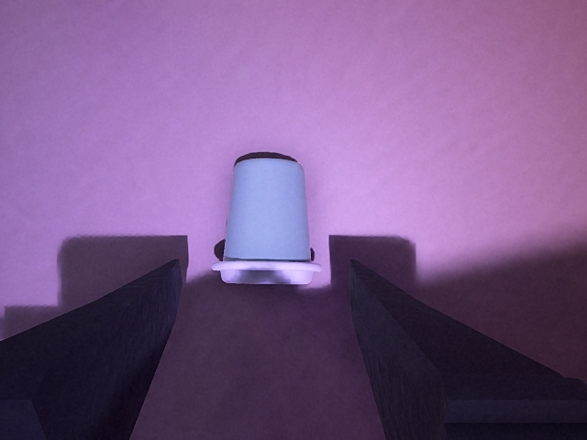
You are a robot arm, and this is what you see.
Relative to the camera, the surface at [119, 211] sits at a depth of 20 centimeters.
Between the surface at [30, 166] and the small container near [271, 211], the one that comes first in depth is the small container near [271, 211].
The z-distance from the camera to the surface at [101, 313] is 12 centimeters.
